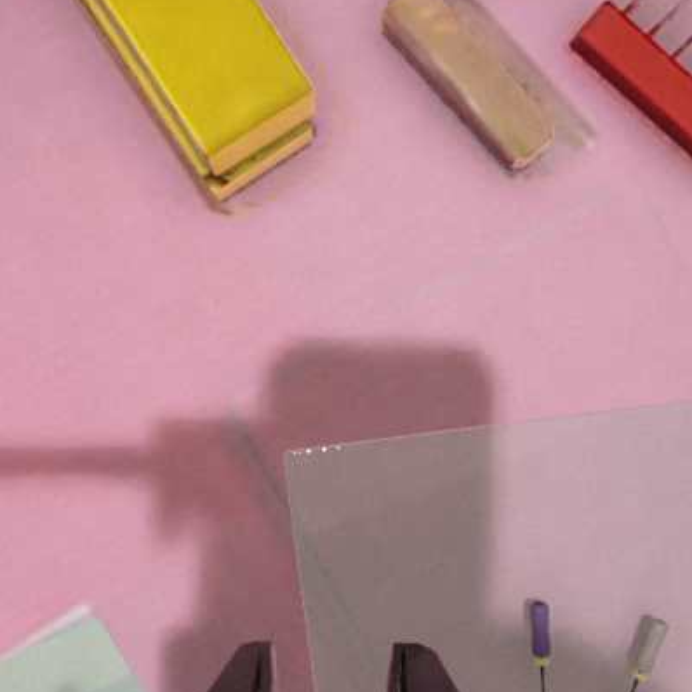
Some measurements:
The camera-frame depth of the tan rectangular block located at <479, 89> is 18 centimetres.
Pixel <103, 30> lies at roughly 18 centimetres from the camera.
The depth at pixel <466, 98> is 18 centimetres.
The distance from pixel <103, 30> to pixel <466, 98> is 7 centimetres.
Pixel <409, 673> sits 9 centimetres from the camera.
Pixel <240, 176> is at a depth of 18 centimetres.
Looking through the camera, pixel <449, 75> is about 18 centimetres away.
